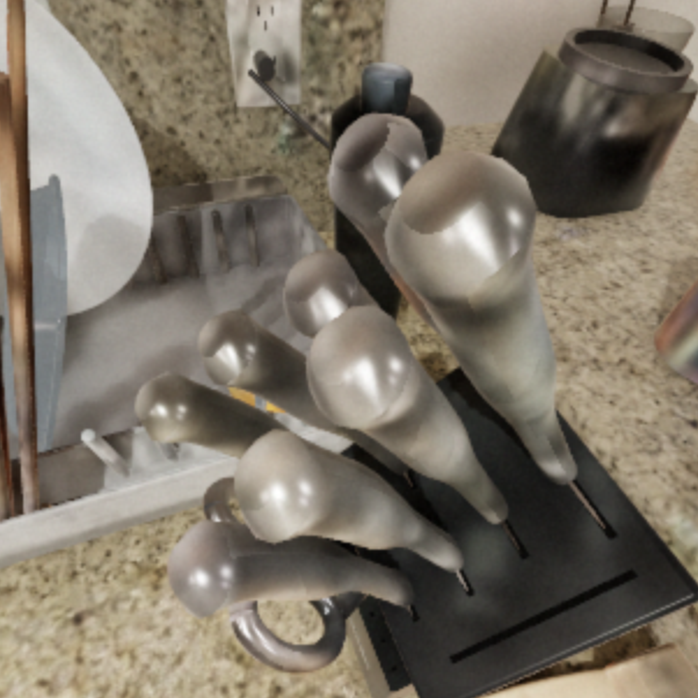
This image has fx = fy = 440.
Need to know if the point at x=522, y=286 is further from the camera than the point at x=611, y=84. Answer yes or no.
No.
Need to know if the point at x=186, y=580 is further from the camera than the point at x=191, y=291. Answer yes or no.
No.
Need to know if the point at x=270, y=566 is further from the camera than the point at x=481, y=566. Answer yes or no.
No.
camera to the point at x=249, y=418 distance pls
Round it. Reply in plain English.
15 cm or so.
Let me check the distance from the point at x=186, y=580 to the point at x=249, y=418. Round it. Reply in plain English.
Straight line: 7 cm.
